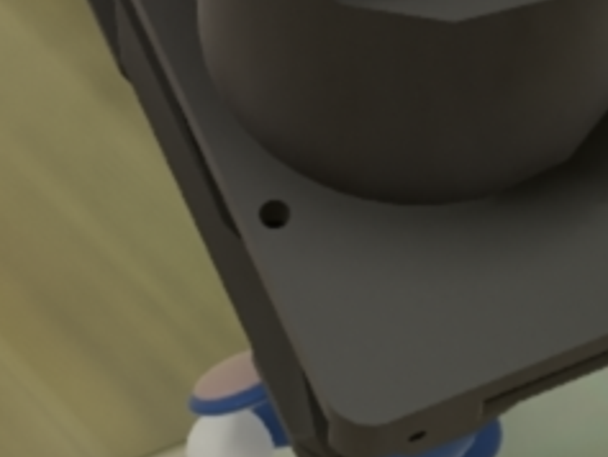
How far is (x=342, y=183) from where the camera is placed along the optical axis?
29.6cm

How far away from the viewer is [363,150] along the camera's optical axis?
0.940ft

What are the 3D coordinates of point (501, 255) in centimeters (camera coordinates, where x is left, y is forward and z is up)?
(-2.5, 29.5, -0.3)

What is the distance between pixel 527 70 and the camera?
0.271m

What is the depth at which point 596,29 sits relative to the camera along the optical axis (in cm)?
27.3

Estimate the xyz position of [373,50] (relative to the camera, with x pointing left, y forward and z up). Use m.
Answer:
(-0.008, 0.265, 0.020)

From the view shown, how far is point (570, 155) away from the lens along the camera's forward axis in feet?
0.987

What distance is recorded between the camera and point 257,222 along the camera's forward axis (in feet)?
0.972

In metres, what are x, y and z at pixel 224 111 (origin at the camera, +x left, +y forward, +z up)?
(0.010, 0.303, 0.015)

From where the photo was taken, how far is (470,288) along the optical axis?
0.293 metres

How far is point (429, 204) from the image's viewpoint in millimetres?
297

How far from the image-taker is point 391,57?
0.266 meters
